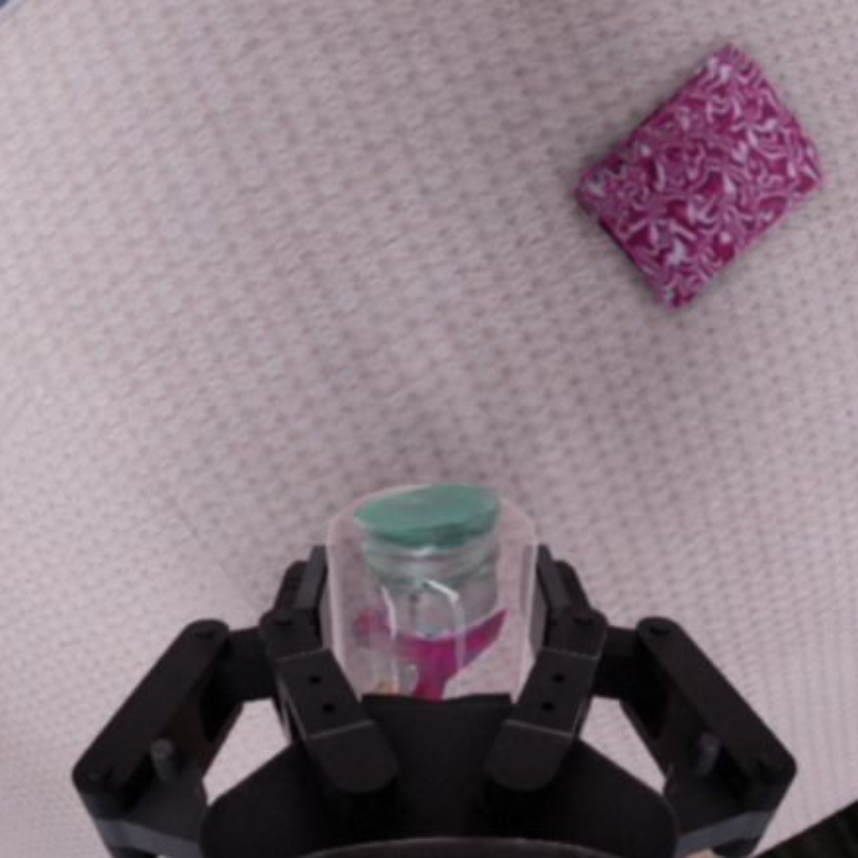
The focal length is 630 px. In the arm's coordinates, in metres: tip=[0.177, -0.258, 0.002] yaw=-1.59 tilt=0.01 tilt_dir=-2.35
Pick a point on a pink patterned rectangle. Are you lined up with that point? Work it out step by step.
Pink patterned rectangle: pixel (657, 198)
Where the gripper would land: (429, 565)
Error right in the image ≈ 0.078 m
Error up in the image ≈ 0.116 m
Image right, in the arm's axes = (cos(yaw), sin(yaw)) = (cos(-1.59), sin(-1.59)) = (-0.019, -1.000)
Image up, in the arm's axes = (-sin(yaw), cos(yaw)) = (1.000, -0.019)
Move = error right * image right + error up * image up = 0.078 * (-0.019, -1.000) + 0.116 * (1.000, -0.019) = (0.115, -0.080) m
New position = tip + move = (0.177, -0.258) + (0.115, -0.080) = (0.292, -0.338) m
Length of the move = sqrt(0.115^2 + (-0.080)^2) = 0.140 m
Lined up (within 0.02 m)? 0.140 >= 0.02, so no
